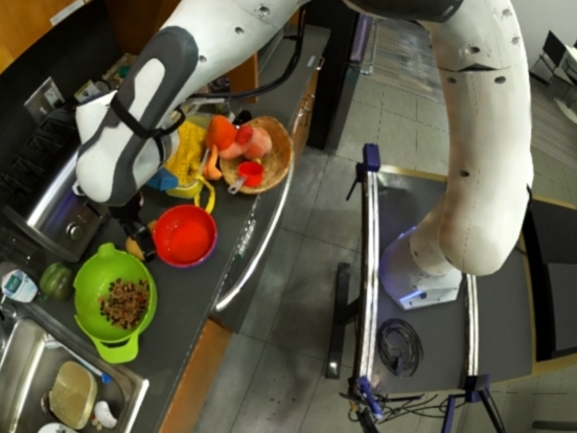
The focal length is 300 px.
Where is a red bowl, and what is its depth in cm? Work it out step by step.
Location: (191, 233)
Endpoints: (184, 204), (184, 266)
Apparent size = 266 − 204 = 62 px
Actual size ≈ 13.6 cm
Distance = focal length × actual size / apparent size = 300 × 13.6 / 62 = 65.8 cm
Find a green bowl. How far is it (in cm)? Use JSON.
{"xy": [115, 261], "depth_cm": 58.0}
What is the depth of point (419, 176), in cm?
75.0
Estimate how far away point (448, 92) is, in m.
0.260
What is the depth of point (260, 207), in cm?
80.1
